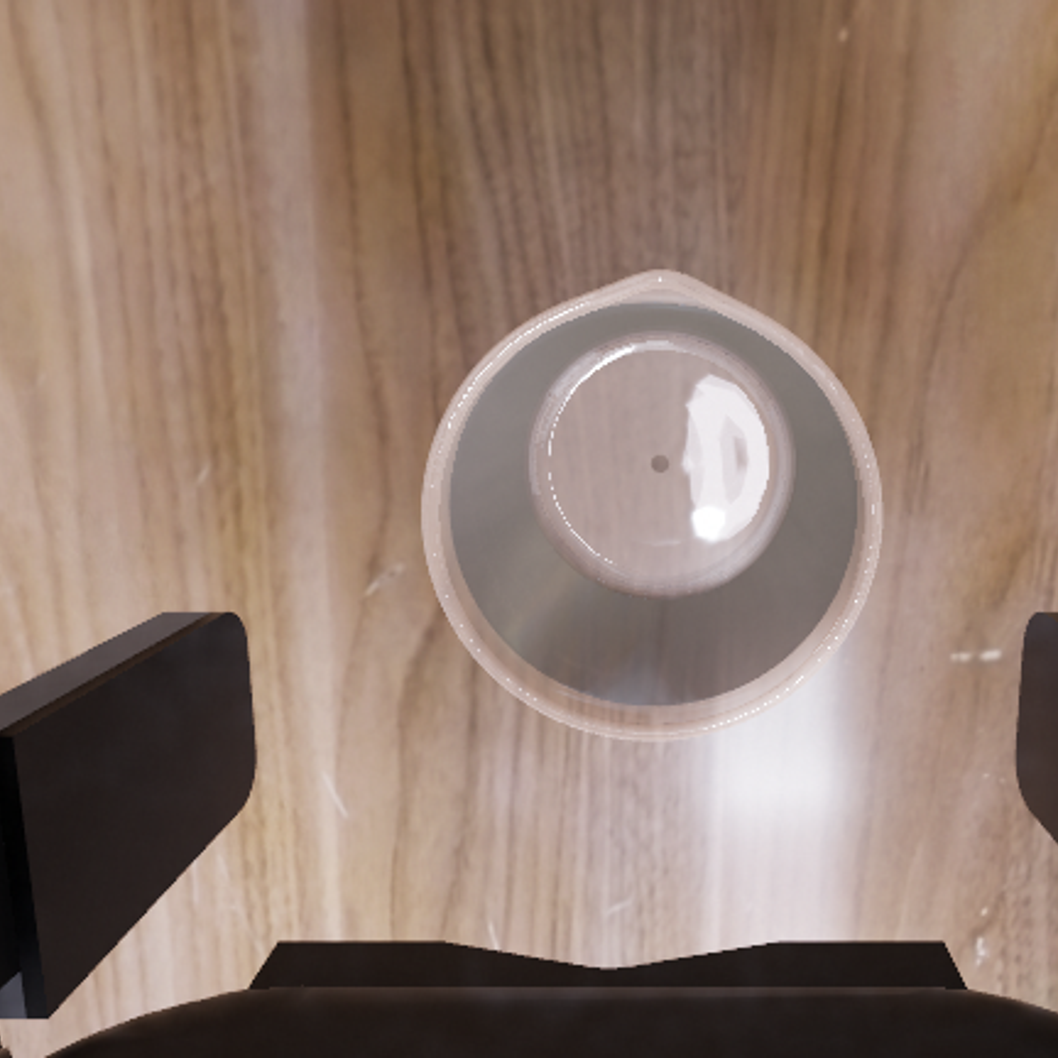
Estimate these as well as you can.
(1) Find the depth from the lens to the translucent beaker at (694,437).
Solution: About 23.7 cm
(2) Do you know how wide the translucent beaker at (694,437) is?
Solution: About 7.2 cm
